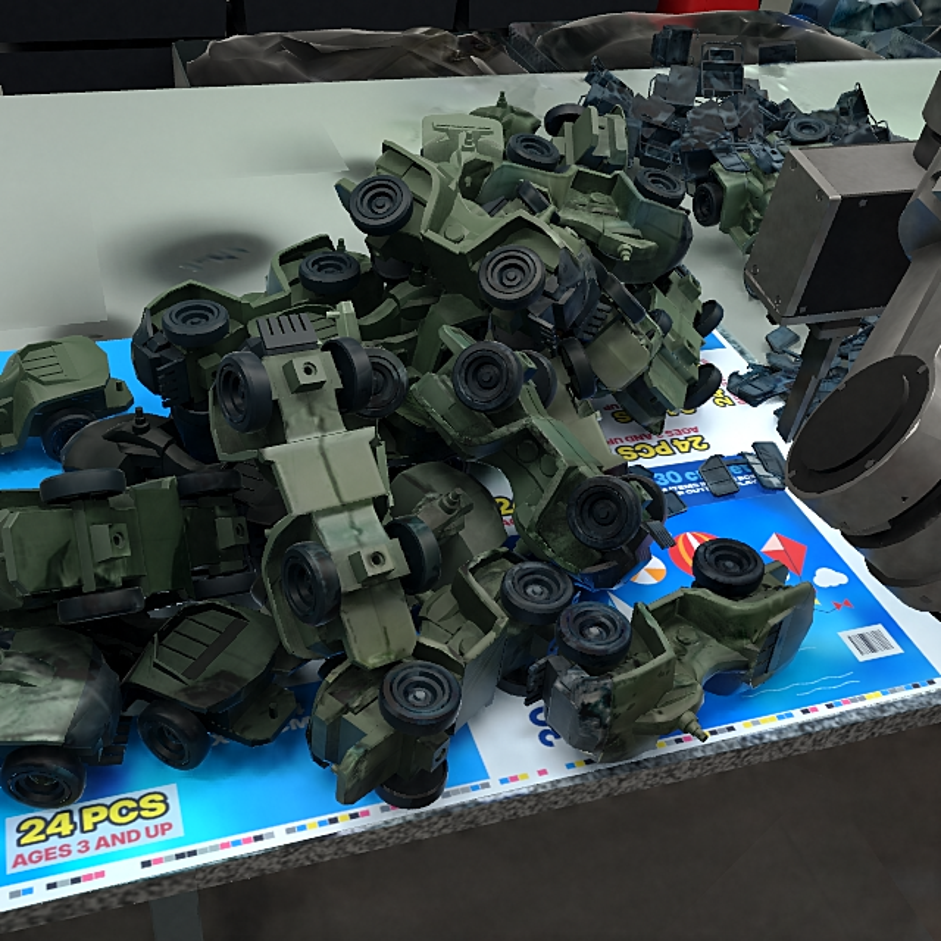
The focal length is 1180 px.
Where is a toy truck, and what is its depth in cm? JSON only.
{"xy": [166, 528], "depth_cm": 70.0}
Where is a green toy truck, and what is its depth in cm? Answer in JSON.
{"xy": [549, 466], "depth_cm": 73.8}
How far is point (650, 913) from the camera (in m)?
1.43
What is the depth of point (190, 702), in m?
0.64
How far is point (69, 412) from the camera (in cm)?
87.8
